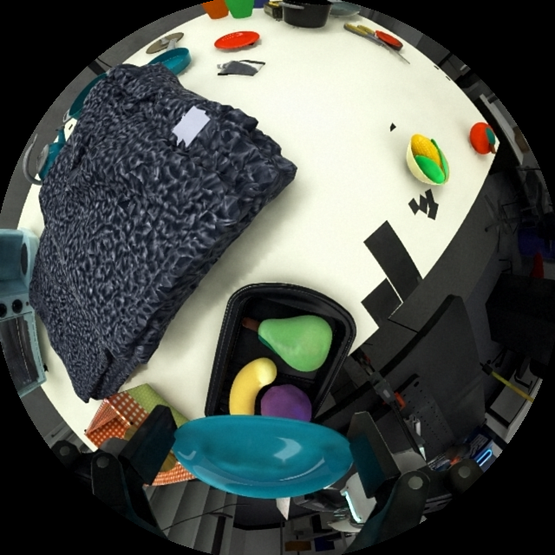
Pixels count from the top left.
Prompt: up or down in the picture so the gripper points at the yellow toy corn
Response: Up.

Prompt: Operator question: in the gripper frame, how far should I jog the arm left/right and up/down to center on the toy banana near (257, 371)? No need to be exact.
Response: 1 inch left; 2 inches down.

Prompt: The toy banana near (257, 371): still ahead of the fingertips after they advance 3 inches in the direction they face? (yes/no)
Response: Yes.

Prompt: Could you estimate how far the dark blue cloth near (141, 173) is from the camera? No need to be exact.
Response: ~5 inches.

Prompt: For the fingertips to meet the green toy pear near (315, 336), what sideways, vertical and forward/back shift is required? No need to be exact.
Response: 2 inches right; 0 inches up; 4 inches forward.

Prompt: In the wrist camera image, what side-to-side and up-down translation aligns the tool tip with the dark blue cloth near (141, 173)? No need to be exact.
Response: 5 inches left; 6 inches up.

